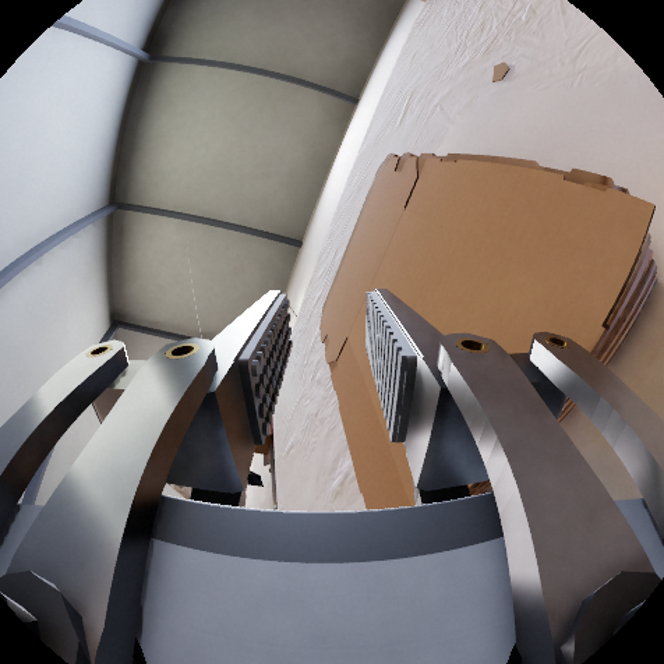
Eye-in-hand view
For this image, determine the depth of the flat cartons near <604, 180>.
[A] 6.7 centimeters [B] 11.7 centimeters [C] 20.5 centimeters
-> [A]
Estimate depth: point <468, 274>.
[A] 4.6 centimeters [B] 14.1 centimeters [C] 8.0 centimeters
-> [B]
How far is point <381, 495> from me, looking through this camera?
[A] 29.1 centimeters [B] 9.5 centimeters [C] 50.8 centimeters [D] 16.6 centimeters
-> [D]
Which is at less depth: point <278, 384> or point <504, 212>?
[A] point <278, 384> [B] point <504, 212>
-> [A]
depth of point <490, 322>
[A] 6.7 centimeters [B] 3.7 centimeters [C] 12.1 centimeters
-> [C]
What's nearer the camera in this picture, point <590, 374> or point <523, 236>?
[A] point <590, 374> [B] point <523, 236>
-> [A]
